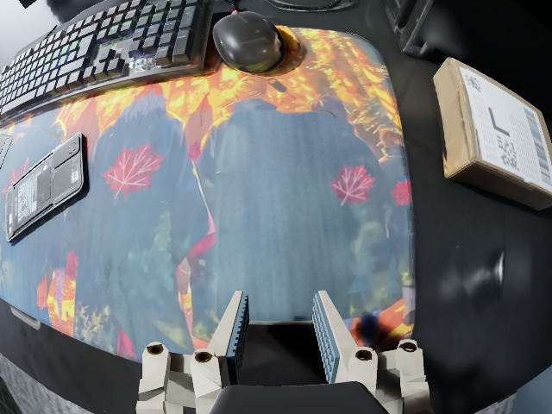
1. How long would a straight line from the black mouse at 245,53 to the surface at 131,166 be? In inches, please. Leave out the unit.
5.6
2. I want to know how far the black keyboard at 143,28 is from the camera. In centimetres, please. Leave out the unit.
19.0
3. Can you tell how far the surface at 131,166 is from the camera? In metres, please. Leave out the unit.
0.189
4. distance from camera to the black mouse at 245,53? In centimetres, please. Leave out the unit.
19.2
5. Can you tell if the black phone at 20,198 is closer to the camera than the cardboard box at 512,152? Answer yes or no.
No.
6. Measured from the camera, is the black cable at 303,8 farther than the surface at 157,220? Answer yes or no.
Yes.
